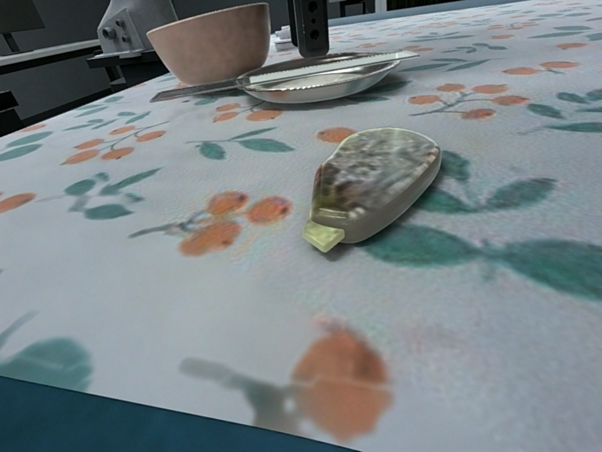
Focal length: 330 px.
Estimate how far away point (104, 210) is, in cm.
15.1
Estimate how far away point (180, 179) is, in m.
0.169
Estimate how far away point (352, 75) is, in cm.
31.2
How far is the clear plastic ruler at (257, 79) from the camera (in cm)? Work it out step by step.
Real size ≈ 21.2 cm
Opposite edges: (152, 97), (415, 53)
Size in pixels = √((415 - 152)² + (97 - 53)²) = 267 px
Distance from the camera = focal length · real size / size in pixels = 330 · 21.2 / 267 = 26.2 cm
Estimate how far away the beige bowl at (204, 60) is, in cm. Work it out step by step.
Real size ≈ 10.4 cm
Opposite edges: (161, 59), (270, 34)
Size in pixels = √((270 - 161)² + (59 - 34)²) = 112 px
Distance from the camera = focal length · real size / size in pixels = 330 · 10.4 / 112 = 30.6 cm
